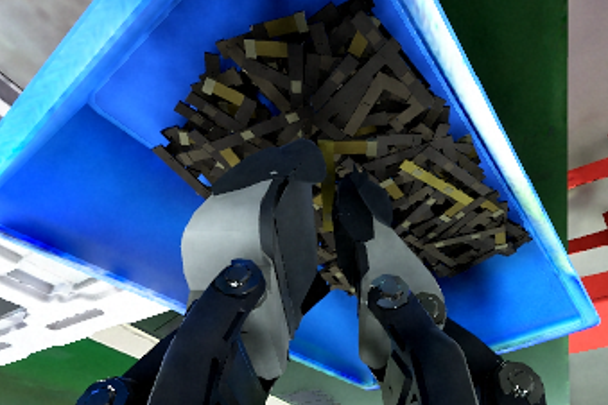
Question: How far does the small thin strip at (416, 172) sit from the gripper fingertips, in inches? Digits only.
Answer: 1.7

